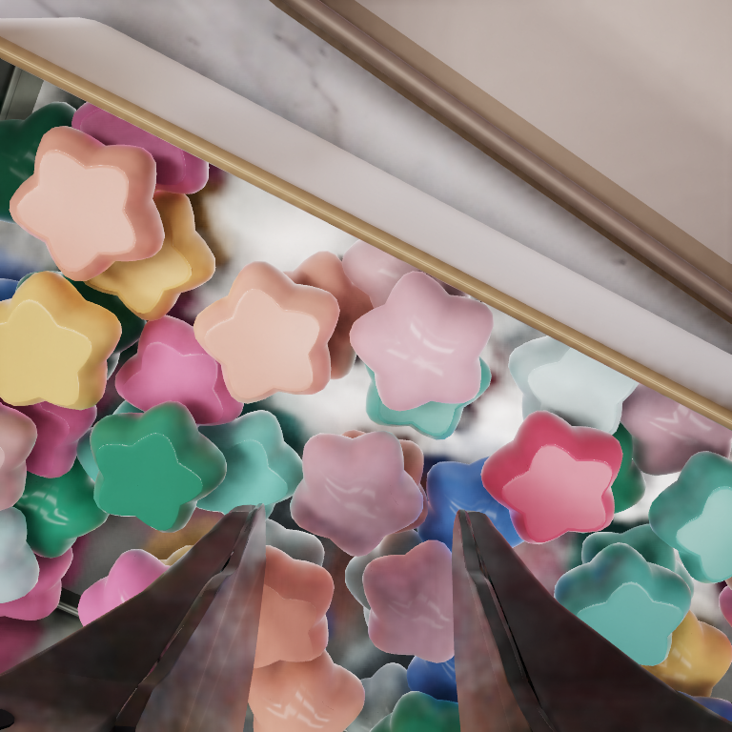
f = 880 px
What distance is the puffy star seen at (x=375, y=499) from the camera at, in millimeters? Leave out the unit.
147
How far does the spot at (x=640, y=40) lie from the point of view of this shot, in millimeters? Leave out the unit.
145
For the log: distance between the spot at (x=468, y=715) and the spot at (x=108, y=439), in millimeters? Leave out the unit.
71
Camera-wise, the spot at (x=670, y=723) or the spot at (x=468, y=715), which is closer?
spot at (x=670, y=723)
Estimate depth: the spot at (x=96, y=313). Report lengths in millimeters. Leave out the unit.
141
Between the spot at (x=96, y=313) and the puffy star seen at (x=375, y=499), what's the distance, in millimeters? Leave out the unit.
54
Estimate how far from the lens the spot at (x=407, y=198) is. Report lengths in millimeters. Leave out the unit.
140
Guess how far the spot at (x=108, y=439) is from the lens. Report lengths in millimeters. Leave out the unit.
145
